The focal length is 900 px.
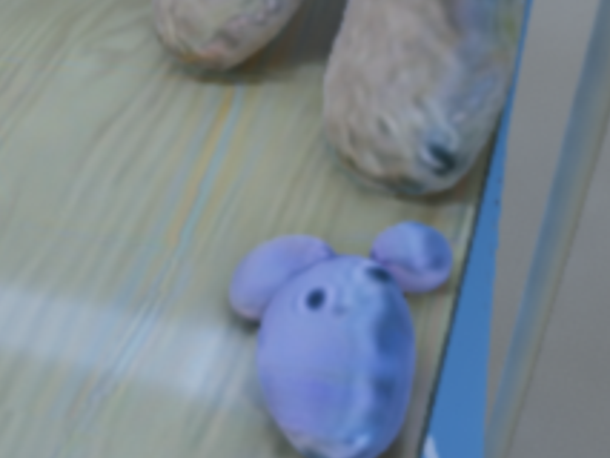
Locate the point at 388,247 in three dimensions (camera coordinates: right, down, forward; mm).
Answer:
(27, 6, 302)

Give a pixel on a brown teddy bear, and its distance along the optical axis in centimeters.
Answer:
(428, 127), 32.1 centimeters

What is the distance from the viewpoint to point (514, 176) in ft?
4.839

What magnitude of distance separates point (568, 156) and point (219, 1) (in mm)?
264

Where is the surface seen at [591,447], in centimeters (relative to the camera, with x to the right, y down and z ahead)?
(34.1, 26.5, 112.1)

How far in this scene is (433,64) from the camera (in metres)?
0.316

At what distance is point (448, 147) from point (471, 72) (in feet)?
0.086

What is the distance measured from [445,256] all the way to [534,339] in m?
0.386

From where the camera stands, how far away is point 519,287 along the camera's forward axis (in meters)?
1.306

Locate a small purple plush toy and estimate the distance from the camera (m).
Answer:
(356, 393), 0.252 m

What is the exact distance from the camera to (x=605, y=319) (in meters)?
1.265

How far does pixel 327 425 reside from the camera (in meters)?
0.249

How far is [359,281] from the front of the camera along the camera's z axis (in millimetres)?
278

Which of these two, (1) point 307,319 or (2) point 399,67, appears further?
(2) point 399,67

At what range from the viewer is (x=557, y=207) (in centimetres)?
57.7

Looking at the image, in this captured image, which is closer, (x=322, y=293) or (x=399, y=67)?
(x=322, y=293)

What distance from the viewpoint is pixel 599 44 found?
495mm

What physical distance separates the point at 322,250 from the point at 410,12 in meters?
0.089
